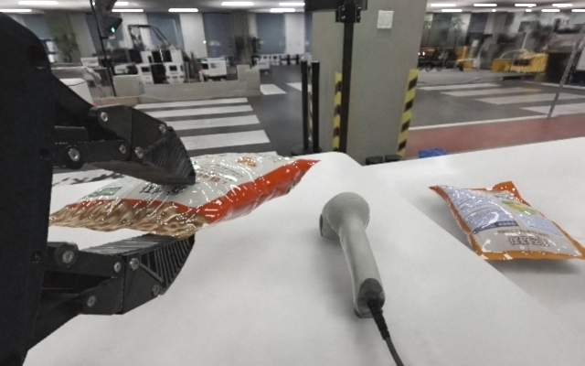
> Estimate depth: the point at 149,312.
Close to 30.5 centimetres.
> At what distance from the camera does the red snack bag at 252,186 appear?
The red snack bag at 252,186 sits about 21.2 centimetres away.
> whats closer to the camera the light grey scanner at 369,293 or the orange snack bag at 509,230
Going with the light grey scanner.
